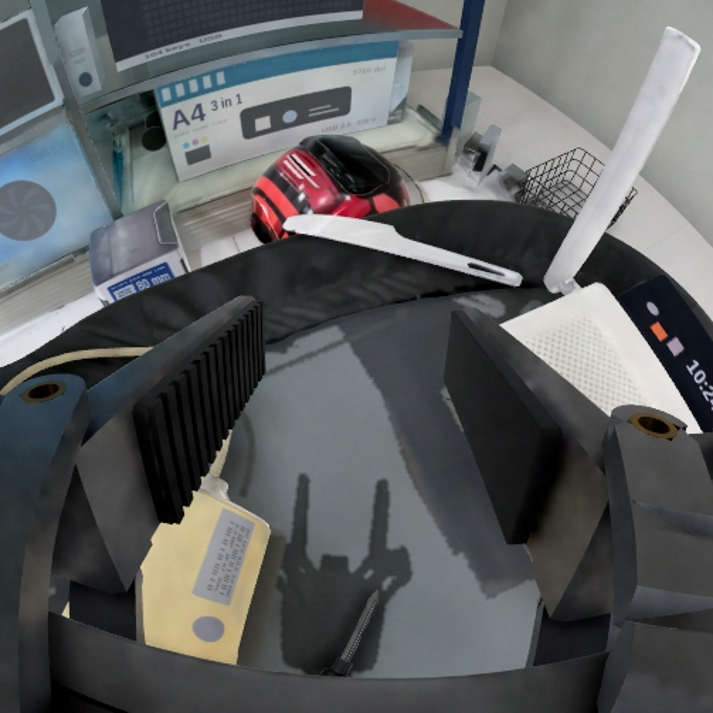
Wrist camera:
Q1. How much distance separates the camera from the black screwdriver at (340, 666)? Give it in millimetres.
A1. 140

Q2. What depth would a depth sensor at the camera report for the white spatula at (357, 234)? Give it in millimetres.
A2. 251

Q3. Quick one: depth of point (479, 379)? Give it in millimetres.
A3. 77

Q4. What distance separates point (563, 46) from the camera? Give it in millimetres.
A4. 1023

